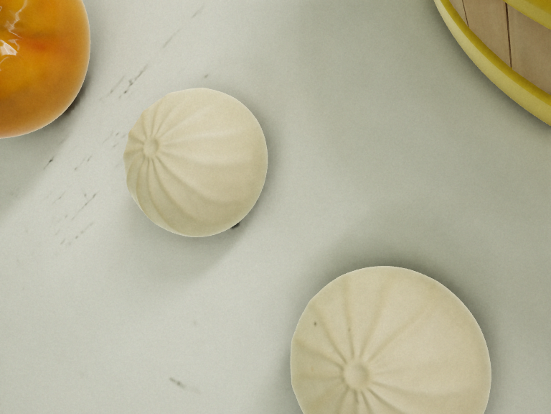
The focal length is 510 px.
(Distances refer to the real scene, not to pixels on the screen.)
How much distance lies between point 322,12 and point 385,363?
0.414 feet

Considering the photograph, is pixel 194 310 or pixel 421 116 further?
pixel 194 310

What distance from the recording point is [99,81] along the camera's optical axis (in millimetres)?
233

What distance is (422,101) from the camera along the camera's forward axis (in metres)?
0.163

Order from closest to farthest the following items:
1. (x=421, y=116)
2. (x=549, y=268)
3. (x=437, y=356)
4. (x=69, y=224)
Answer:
1. (x=437, y=356)
2. (x=549, y=268)
3. (x=421, y=116)
4. (x=69, y=224)

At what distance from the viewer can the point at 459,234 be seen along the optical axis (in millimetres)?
151

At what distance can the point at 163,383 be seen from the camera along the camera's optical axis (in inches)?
7.45

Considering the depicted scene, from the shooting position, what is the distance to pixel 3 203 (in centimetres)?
24.9

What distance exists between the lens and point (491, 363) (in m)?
0.141

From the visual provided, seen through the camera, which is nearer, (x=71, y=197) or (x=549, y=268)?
(x=549, y=268)

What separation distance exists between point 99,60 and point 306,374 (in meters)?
0.176

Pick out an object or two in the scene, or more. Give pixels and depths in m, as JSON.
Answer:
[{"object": "white bun", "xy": [171, 192], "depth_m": 0.158}]

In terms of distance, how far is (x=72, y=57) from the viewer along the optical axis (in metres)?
0.208

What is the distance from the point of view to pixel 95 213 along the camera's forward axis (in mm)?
220

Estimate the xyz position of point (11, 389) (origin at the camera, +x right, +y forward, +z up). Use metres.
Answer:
(-0.115, 0.225, -0.080)

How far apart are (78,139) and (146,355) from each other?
103mm

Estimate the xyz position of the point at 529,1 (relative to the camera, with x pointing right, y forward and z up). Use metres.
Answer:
(0.048, 0.096, 0.038)

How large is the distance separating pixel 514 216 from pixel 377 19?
0.080 m
